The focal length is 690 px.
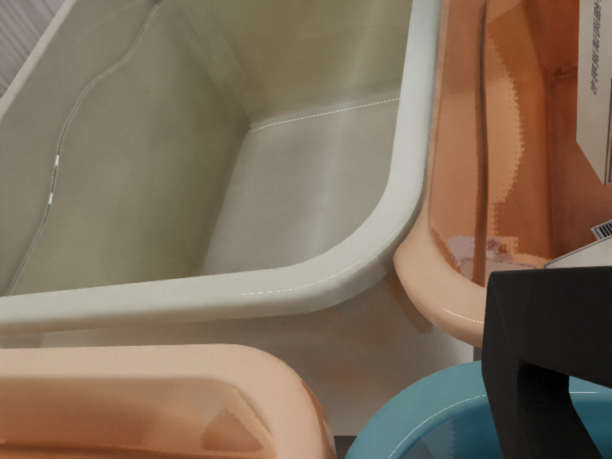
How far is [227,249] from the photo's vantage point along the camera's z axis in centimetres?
47.1

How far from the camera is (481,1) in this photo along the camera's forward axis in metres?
0.304

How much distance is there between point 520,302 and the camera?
75 mm

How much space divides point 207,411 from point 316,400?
44 millimetres

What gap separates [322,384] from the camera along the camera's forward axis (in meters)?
0.280

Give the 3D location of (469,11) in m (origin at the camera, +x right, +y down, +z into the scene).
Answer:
(0.067, -0.089, 0.282)

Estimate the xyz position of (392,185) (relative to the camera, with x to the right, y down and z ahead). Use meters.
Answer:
(0.026, -0.013, 0.204)

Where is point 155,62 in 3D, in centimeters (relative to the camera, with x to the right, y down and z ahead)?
(-9.9, -11.0, 45.5)

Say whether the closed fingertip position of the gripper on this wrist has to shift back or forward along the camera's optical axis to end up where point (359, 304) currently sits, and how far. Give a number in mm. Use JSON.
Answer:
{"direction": "forward", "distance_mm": 130}

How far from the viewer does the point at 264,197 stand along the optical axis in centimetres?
48.9

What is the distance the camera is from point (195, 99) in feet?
1.606

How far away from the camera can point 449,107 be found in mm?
236

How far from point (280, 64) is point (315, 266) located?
0.335 meters

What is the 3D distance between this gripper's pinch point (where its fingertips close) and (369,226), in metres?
0.113

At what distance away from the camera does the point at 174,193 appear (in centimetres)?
45.0

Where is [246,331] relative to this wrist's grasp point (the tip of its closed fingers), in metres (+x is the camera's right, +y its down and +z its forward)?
(-0.006, 0.022, 0.151)

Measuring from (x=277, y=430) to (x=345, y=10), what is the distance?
0.354 m

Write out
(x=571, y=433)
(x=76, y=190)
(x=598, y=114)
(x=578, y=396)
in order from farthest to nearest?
1. (x=76, y=190)
2. (x=598, y=114)
3. (x=578, y=396)
4. (x=571, y=433)

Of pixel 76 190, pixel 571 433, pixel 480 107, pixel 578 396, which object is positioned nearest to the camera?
pixel 571 433

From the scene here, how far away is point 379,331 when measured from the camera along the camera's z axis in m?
0.238

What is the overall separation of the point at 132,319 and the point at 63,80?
0.212 m

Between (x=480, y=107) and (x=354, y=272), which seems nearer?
(x=354, y=272)

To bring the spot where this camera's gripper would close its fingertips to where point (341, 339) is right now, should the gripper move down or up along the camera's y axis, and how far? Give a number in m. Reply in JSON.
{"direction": "down", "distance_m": 0.024}

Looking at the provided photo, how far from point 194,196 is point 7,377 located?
0.847 feet

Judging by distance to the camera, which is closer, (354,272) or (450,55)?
(354,272)

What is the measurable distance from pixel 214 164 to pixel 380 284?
11.82 inches

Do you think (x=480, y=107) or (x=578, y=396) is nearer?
(x=578, y=396)
